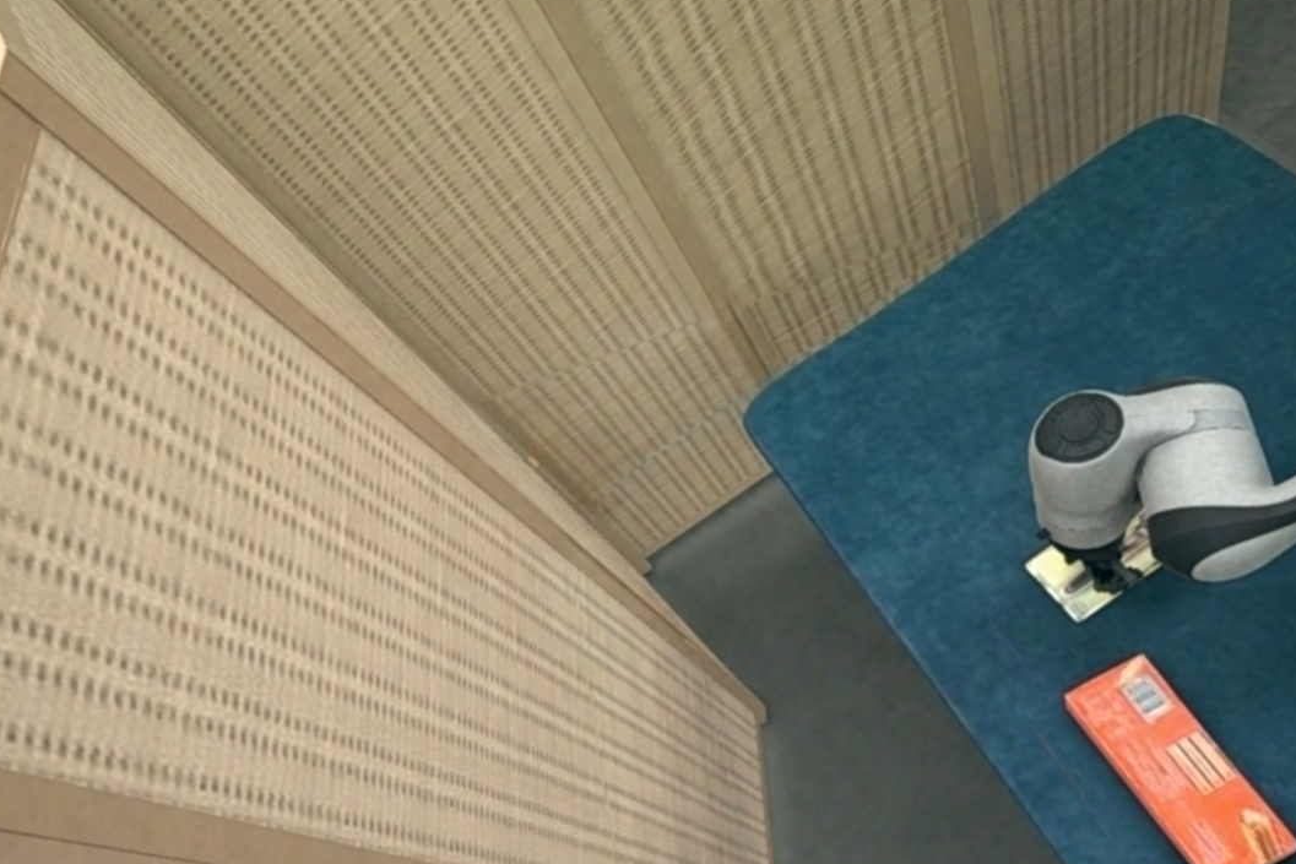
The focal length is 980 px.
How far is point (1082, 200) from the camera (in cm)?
133.6
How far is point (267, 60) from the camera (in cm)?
116.3
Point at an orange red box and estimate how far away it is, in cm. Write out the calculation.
Location: (1160, 773)
Opposite edges: (1142, 803), (1216, 746)
Apparent size = √((1216 − 1142)² + (803 − 746)²) = 93 px
Physical size ≈ 9.2 cm
Depth = focal length × physical size ÷ apparent size = 980 × 9.2 ÷ 93 = 96.9 cm
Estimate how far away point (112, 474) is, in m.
0.662
